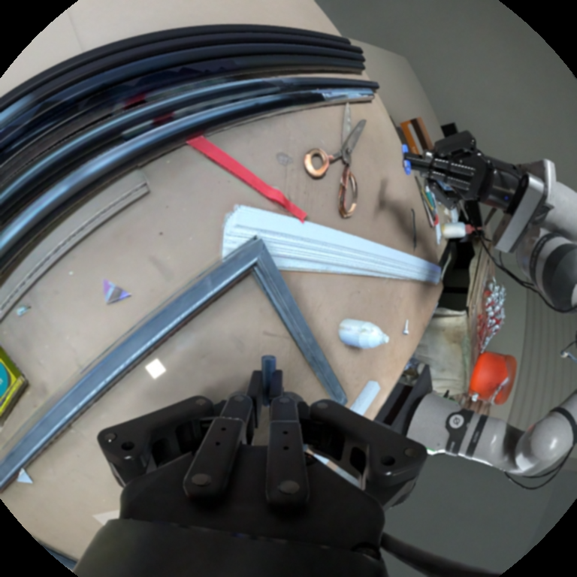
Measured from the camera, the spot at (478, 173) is 9.6 inches away.
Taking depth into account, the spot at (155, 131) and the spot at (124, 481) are 10.1 inches apart.
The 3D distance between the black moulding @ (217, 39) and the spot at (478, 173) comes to 15.2 inches.
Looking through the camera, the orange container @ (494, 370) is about 35.5 inches away.
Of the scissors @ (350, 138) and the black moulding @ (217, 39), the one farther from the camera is the scissors.
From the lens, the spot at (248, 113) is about 9.1 inches away.
